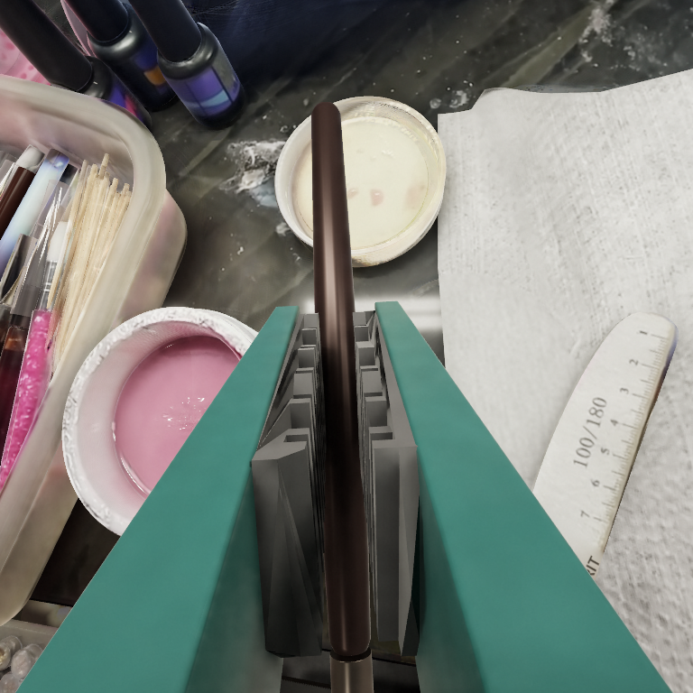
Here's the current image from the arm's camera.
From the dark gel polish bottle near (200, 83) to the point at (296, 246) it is 0.071 m.
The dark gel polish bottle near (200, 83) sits 0.167 m from the camera.
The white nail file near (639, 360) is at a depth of 0.140 m.
